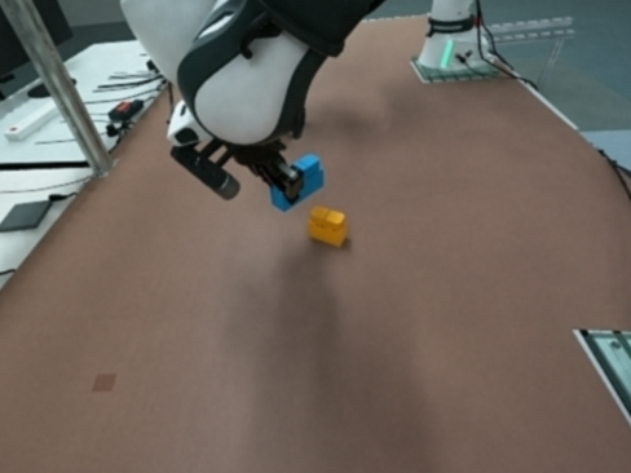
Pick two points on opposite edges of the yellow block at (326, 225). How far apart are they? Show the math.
Actual span ≈ 6.9 cm
Endpoints: (309, 219), (346, 232)
Span in the image = √((346 − 309)² + (232 − 219)²) = 39 px
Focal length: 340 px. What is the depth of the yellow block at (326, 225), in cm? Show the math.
Distance = focal length × actual span / span in the image = 340 × 6.9 / 39 = 60.2 cm
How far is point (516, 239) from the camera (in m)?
0.582
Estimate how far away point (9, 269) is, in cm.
67.6
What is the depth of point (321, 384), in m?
0.441
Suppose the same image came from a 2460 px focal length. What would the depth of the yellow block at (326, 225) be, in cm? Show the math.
Distance = focal length × actual span / span in the image = 2460 × 6.9 / 39 = 435.2 cm
